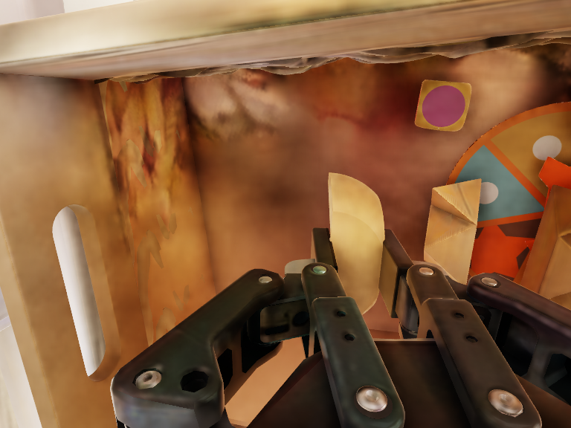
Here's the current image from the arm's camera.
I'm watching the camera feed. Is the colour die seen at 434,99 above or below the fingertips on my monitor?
Above
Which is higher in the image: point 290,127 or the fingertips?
Point 290,127
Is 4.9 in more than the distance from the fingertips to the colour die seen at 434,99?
Yes
